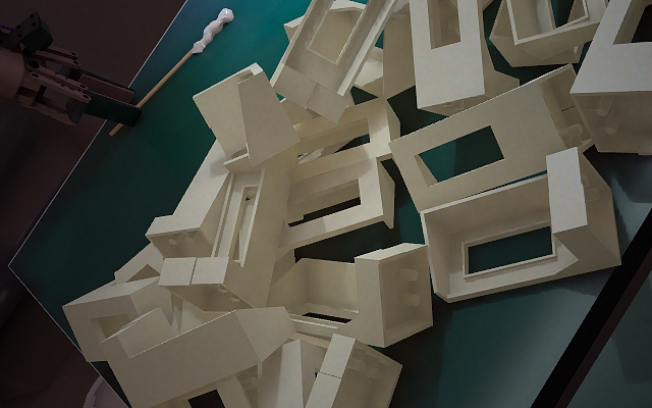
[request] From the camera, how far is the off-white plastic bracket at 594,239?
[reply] around 40.7 centimetres
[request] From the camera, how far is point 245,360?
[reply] around 46.0 centimetres
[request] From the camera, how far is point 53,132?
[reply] around 244.5 centimetres
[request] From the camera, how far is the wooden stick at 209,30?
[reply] around 78.8 centimetres
